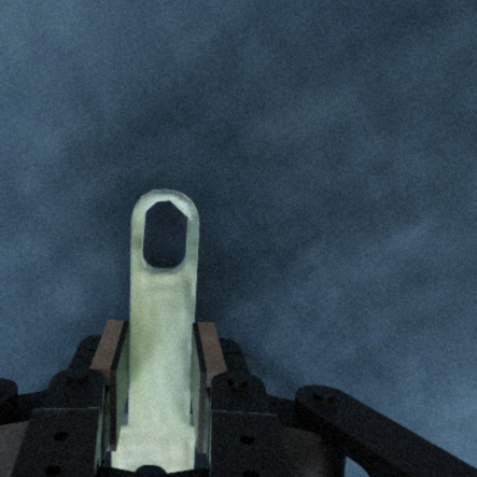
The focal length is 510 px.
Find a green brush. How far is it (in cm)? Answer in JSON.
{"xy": [169, 321], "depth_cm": 15.5}
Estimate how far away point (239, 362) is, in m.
0.138
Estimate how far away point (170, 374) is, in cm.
15.8
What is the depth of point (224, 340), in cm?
15.2
